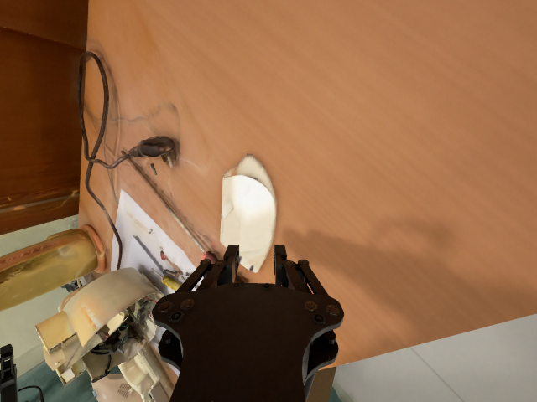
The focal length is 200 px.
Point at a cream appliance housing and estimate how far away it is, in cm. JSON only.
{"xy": [80, 338], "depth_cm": 32.1}
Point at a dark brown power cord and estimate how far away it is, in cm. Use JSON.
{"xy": [160, 141], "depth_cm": 27.0}
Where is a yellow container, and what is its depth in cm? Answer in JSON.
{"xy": [28, 277], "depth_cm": 45.2}
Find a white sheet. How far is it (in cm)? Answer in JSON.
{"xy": [158, 241], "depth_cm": 38.5}
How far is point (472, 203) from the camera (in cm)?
14.7
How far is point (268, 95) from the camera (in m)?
0.20
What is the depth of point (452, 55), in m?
0.13
